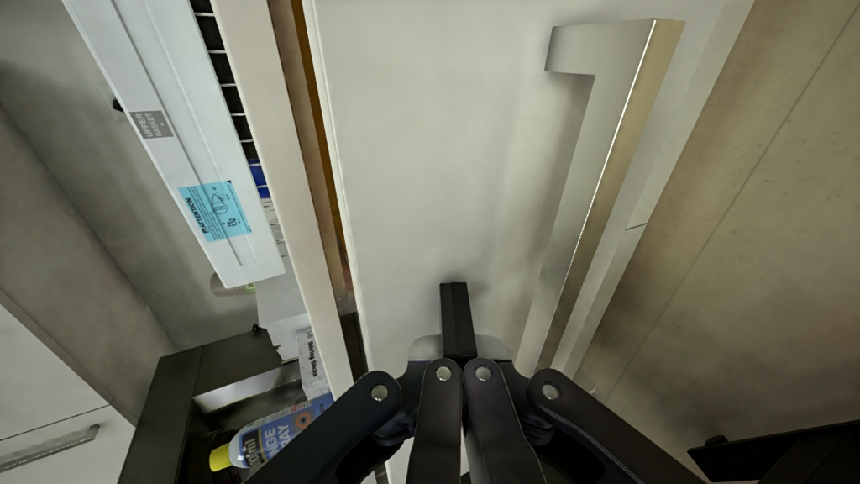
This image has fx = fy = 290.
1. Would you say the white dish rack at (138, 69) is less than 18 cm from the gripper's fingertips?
no
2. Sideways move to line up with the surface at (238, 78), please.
16.5 cm to the left
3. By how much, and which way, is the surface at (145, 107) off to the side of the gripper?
33.5 cm to the left
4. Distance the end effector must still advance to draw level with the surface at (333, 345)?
17.8 cm
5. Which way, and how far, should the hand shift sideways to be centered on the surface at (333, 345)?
15.2 cm to the left
